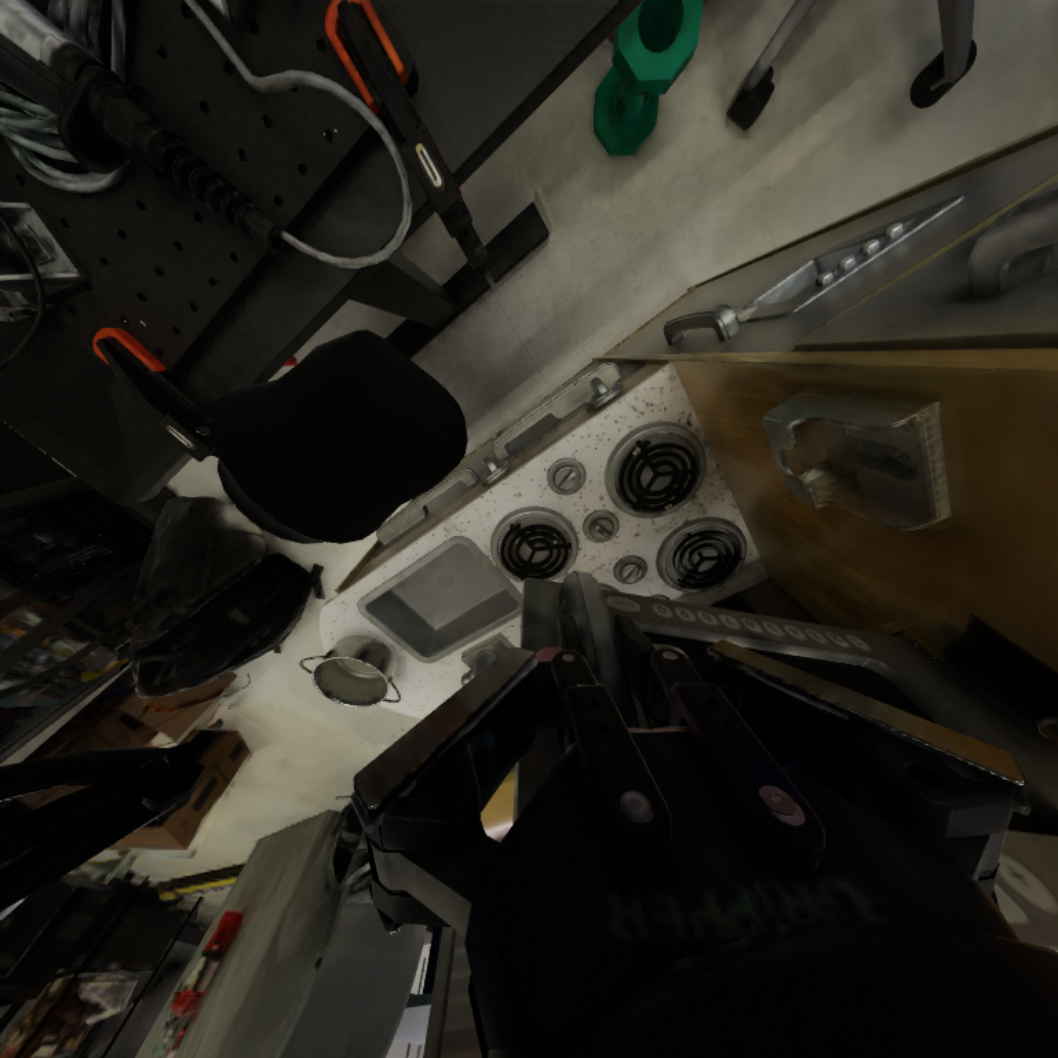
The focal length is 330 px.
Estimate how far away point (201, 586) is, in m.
0.881
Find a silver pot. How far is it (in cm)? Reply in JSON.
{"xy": [338, 678], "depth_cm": 61.4}
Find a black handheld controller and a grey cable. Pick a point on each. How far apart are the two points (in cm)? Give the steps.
Black handheld controller: pixel (90, 97), depth ≈ 16.5 cm
Grey cable: pixel (310, 80), depth ≈ 16.3 cm
Gap in the image plane ≈ 11.3 cm
Depth gap = 16.5 - 16.3 = 0.2 cm
Distance = sqrt(gap in the image plane^2 + depth gap^2) = sqrt(11.3^2 + 0.2^2) = 11.3 cm
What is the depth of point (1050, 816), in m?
0.152
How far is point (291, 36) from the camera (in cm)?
18.2
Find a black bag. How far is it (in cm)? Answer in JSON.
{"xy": [168, 586], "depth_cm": 83.5}
